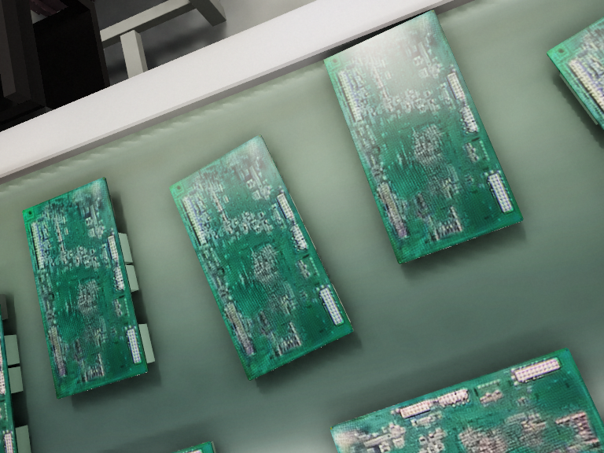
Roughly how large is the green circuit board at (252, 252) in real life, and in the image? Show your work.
Real size ≈ 16.4 cm
Edges: (210, 162), (301, 356)
Size in pixels = sqrt((301 - 210)^2 + (356 - 162)^2) = 214 px
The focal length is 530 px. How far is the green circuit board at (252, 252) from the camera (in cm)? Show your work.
Distance = focal length * real size / size in pixels = 530 * 16.4 / 214 = 40.6 cm
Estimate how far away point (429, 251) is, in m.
0.360
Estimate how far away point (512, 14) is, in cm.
38.2
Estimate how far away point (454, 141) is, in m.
0.365
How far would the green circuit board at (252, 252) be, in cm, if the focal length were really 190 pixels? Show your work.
Distance = focal length * real size / size in pixels = 190 * 16.4 / 214 = 14.6 cm
